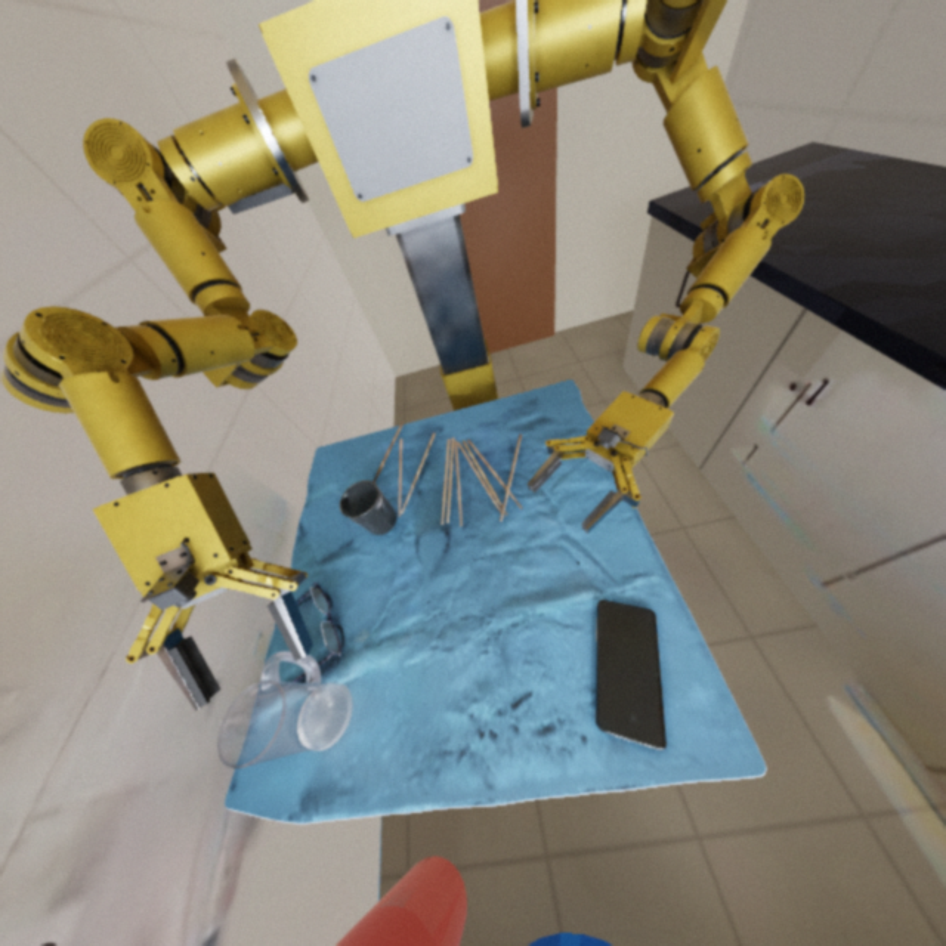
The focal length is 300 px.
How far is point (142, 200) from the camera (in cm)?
47.8
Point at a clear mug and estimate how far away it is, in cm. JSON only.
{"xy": [253, 735], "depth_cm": 39.0}
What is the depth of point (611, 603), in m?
0.463
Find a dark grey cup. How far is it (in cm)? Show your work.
Location: (358, 507)
Endpoints: (348, 487), (390, 530)
Apparent size = sqrt((390 - 348)^2 + (530 - 487)^2) = 60 px
Real size: about 12.2 cm
Depth = focal length * real size / apparent size = 300 * 12.2 / 60 = 61.0 cm
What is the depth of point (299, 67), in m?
0.445
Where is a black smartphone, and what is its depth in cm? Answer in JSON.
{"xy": [618, 640], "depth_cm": 43.5}
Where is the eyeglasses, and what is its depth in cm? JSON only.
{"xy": [318, 591], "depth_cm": 57.0}
